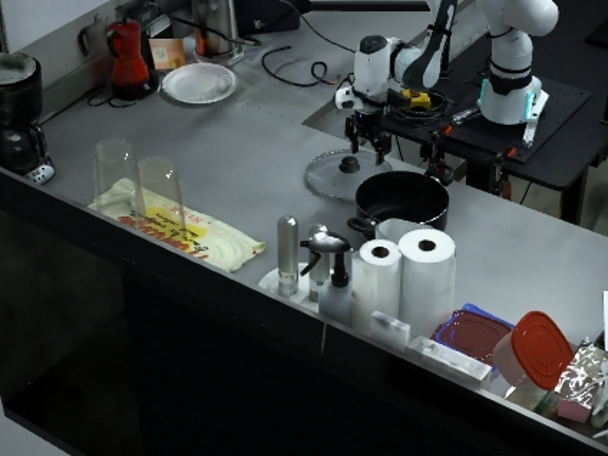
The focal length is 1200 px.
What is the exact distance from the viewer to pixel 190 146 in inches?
137.88

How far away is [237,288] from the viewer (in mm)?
2864

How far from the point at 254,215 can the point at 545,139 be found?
2.854 feet

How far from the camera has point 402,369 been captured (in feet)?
8.718

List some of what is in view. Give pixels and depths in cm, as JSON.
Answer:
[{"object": "paper towel roll", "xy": [426, 309], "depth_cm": 270.0}, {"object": "red coffee pot", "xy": [119, 30], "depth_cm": 359.0}, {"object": "long white box", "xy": [475, 372], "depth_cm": 257.4}]

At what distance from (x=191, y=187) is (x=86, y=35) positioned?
0.664 meters

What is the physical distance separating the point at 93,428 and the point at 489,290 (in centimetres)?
151.7

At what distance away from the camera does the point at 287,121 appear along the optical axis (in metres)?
3.613

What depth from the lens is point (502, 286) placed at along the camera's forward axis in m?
2.992

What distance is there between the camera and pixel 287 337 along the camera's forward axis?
2.845 metres

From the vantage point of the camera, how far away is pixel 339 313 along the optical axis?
2738 millimetres

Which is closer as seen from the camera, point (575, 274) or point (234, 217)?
point (575, 274)

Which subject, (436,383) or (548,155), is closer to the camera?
(436,383)

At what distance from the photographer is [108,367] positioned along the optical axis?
408.0cm

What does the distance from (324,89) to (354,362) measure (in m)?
1.259

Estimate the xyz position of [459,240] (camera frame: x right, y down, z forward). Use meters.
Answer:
(0.406, 0.032, 3.142)

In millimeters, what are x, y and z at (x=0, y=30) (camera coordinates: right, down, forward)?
(-735, -477, 2909)

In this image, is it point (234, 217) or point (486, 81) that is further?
point (486, 81)
